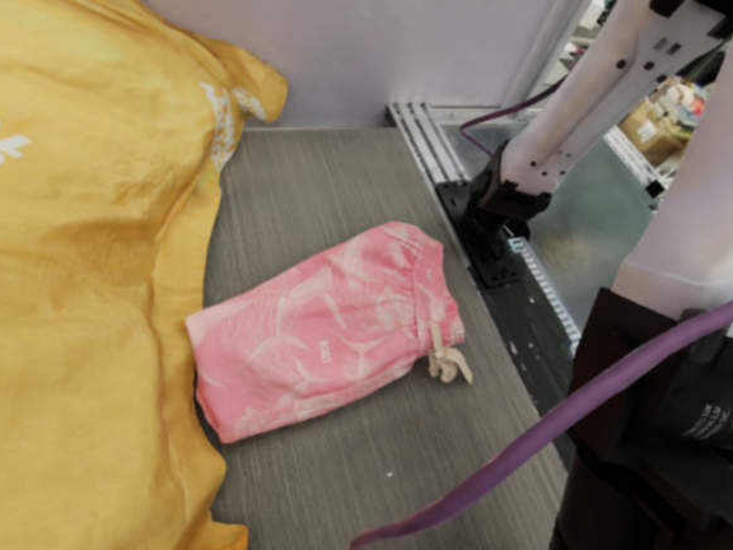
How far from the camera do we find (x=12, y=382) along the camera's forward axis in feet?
0.78

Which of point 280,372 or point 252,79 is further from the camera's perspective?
point 252,79

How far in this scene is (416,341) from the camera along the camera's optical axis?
34.5 cm

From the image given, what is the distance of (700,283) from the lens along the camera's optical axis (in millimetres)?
107

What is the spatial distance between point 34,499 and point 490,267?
1.504 ft

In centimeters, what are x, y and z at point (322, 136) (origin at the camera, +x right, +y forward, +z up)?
(-6.3, 54.5, 23.0)

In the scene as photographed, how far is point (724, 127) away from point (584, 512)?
192 mm

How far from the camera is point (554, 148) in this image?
0.897 ft

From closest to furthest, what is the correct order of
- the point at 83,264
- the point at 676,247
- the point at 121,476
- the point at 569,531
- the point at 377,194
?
the point at 676,247 → the point at 569,531 → the point at 121,476 → the point at 83,264 → the point at 377,194

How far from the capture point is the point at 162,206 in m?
0.37

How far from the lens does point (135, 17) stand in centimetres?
38.8

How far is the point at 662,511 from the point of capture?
11.8 centimetres

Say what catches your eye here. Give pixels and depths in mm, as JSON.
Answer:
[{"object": "pink cloth", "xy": [306, 341], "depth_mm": 343}]

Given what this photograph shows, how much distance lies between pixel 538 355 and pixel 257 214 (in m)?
0.42

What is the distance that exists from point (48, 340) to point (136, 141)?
205 millimetres

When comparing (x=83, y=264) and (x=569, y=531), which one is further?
(x=83, y=264)

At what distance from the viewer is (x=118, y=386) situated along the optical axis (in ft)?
0.86

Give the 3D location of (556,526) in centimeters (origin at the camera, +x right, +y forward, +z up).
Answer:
(11.1, 16.8, -14.5)
